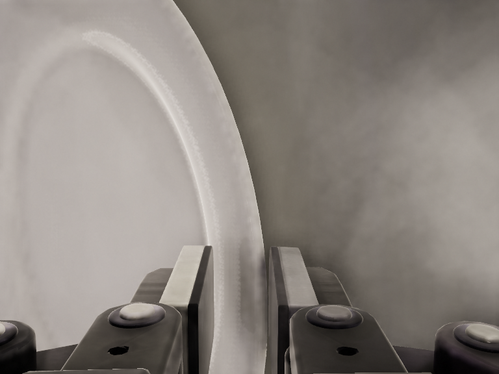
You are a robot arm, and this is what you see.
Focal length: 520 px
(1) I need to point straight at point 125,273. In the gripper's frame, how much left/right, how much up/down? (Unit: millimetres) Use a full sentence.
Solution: The in-plane displacement from the gripper axis to point 125,273 amounts to 40 mm to the left and 15 mm down.
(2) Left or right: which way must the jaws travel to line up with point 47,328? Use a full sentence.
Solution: Point 47,328 lies to the gripper's left.
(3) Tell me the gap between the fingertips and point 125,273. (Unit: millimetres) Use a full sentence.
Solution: From the fingertips, the distance to point 125,273 comes to 70 mm.
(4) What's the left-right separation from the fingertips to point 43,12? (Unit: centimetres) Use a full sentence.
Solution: The left/right displacement of point 43,12 relative to the tool tip is 6.7 cm to the left.
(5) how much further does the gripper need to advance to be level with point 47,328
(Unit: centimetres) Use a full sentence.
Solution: Moving straight along its axis, the tool tip reaches the level of point 47,328 after 9.4 cm.
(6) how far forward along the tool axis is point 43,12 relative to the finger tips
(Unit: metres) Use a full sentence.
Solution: The axial distance from the jaws to point 43,12 is 0.067 m.
